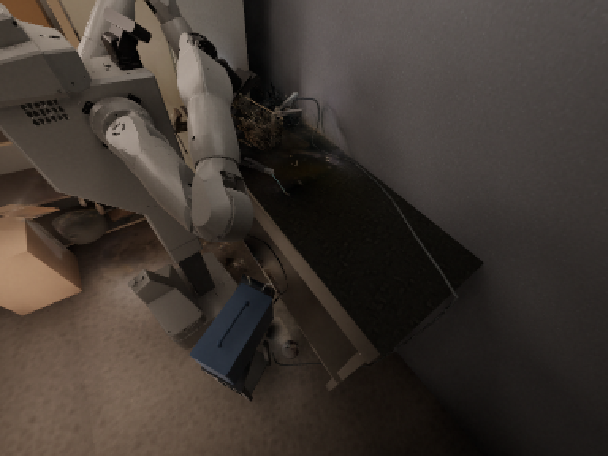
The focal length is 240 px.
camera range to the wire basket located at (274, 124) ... 1.26 m
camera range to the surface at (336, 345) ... 1.37 m
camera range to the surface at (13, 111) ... 0.64 m
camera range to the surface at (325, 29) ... 1.19 m
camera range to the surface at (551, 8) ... 0.58 m
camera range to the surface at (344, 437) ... 1.47 m
